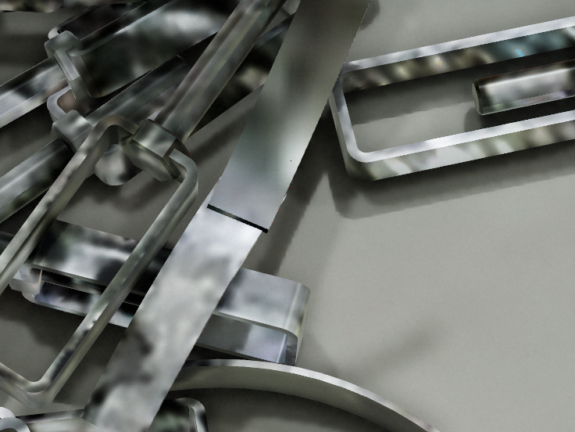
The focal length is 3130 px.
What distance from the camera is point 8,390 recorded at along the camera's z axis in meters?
0.771

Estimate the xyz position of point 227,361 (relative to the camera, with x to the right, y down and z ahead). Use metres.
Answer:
(-0.015, 0.037, 0.794)

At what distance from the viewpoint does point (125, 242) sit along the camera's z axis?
0.791 m

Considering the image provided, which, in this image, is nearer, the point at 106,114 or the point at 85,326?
the point at 85,326

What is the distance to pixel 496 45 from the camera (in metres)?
0.834

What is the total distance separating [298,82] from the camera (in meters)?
0.809

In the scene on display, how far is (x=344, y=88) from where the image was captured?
83.8 centimetres

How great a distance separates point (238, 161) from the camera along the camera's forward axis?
79.9 centimetres

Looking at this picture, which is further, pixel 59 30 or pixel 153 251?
pixel 59 30

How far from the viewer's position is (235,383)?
806 millimetres

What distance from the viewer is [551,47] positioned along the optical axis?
843 mm

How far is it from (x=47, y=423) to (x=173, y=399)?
3.3 cm

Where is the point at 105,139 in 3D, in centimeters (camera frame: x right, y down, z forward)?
(-4.6, -1.9, 79.2)

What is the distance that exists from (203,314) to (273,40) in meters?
0.087

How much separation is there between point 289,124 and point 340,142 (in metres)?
0.030

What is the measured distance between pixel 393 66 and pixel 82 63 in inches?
3.25
